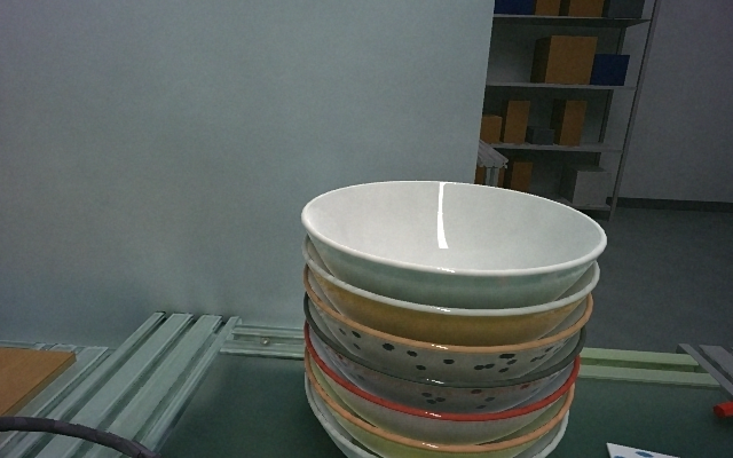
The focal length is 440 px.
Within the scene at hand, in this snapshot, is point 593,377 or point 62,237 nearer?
point 593,377

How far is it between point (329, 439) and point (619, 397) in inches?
9.33

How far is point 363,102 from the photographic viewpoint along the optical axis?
378 millimetres

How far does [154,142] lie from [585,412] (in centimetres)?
42.7

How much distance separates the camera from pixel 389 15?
355 mm

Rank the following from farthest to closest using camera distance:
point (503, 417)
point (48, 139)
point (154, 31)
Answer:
point (48, 139) → point (154, 31) → point (503, 417)

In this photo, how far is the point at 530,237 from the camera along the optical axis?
0.28 meters

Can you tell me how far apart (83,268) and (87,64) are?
197mm

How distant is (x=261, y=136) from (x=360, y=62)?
10.7 cm

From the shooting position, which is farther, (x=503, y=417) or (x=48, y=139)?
(x=48, y=139)

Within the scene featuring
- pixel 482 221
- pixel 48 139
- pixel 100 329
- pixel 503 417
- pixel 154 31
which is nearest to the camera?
pixel 503 417

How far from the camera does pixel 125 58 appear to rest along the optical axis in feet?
1.24

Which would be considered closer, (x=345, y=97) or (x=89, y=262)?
(x=345, y=97)

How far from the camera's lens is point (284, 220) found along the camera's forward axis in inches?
16.39

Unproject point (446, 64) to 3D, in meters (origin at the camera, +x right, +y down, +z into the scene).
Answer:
(0.066, -0.135, 0.365)

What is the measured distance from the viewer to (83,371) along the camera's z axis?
14.87 inches

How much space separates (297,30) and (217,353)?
28.4cm

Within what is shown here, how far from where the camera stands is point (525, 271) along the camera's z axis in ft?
0.57

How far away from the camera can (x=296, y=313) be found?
1.468 ft

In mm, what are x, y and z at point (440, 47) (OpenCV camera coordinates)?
(60, -148, 361)

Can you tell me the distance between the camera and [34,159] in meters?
0.41

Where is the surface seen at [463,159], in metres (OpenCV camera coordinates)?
(0.085, -0.061, 0.389)

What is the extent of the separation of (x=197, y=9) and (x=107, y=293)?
0.29 m
